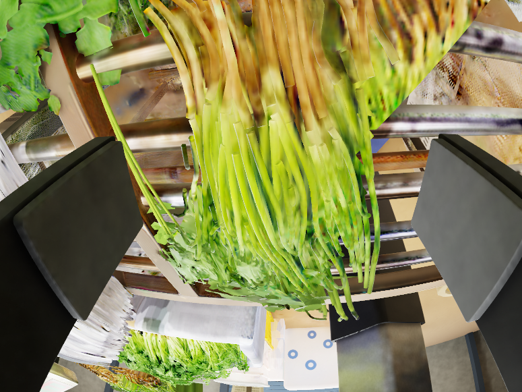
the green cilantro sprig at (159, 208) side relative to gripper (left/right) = Left.
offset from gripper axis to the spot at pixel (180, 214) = Left by 6.8cm, then down by 7.6cm.
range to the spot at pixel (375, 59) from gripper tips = 9.4cm.
